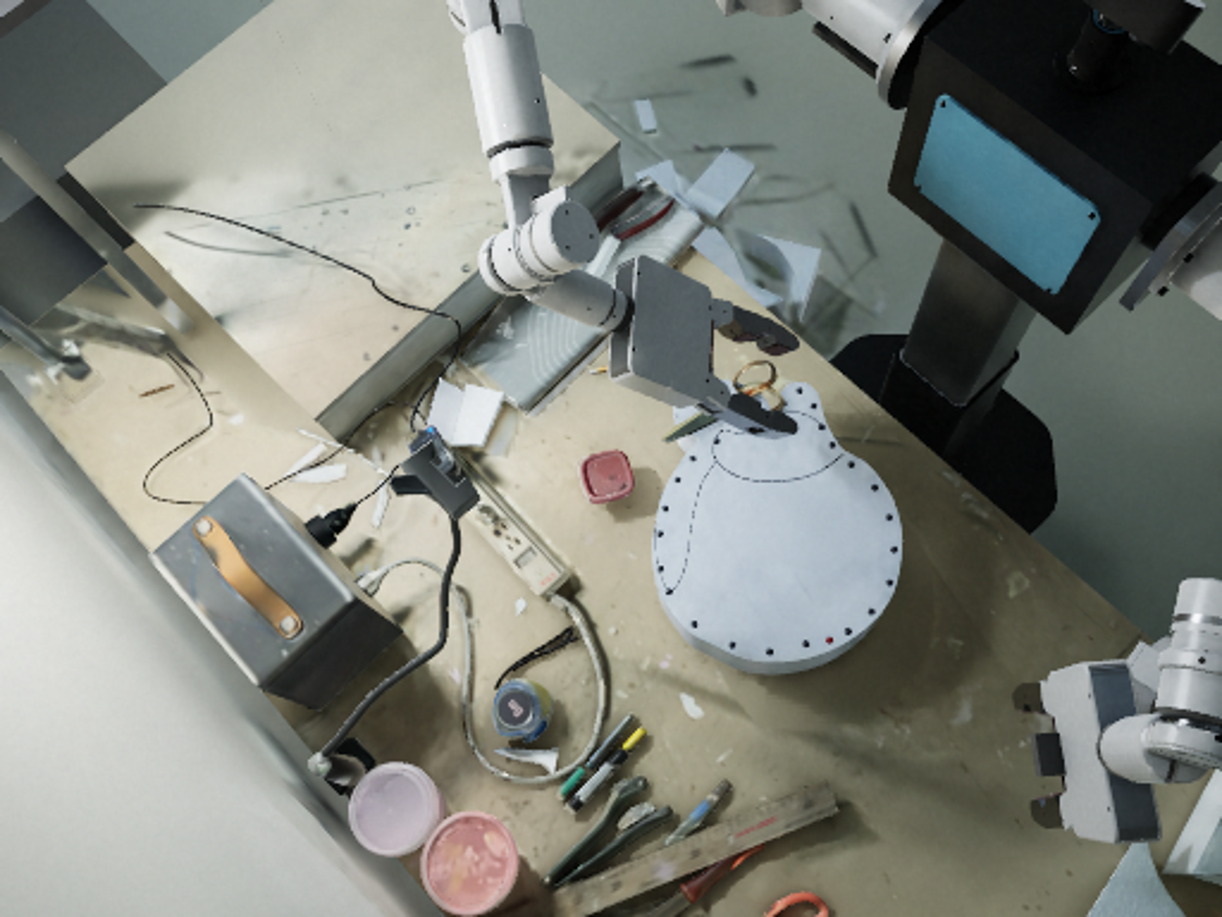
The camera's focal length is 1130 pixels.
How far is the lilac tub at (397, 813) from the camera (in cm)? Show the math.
Physical span ~ 11.3 cm
Edges: (360, 843), (428, 776)
Span in pixels = sqrt((428 - 360)**2 + (843 - 776)**2) = 95 px
Distance from the camera = focal length * physical span / span in pixels = 1130 * 11.3 / 95 = 134.4 cm
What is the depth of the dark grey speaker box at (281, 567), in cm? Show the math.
Physical span ~ 30.5 cm
Edges: (217, 494), (368, 666)
Span in pixels = sqrt((368 - 217)**2 + (666 - 494)**2) = 229 px
Distance from the camera = focal length * physical span / span in pixels = 1130 * 30.5 / 229 = 150.5 cm
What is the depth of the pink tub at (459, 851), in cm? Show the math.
Physical span ~ 12.0 cm
Edges: (420, 864), (517, 864)
Span in pixels = 517 - 420 = 97 px
Distance from the camera = focal length * physical span / span in pixels = 1130 * 12.0 / 97 = 139.8 cm
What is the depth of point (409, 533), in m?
1.626
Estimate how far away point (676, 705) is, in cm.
150.9
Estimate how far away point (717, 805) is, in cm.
145.5
